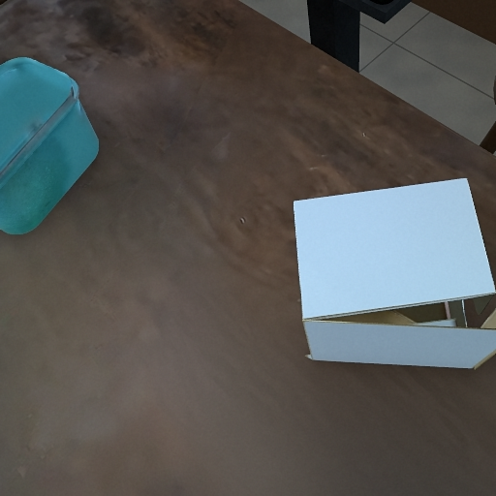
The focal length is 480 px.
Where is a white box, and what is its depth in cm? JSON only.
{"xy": [407, 262], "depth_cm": 23.2}
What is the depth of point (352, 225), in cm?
24.6
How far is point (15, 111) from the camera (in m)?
0.436
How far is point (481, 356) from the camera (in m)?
0.267
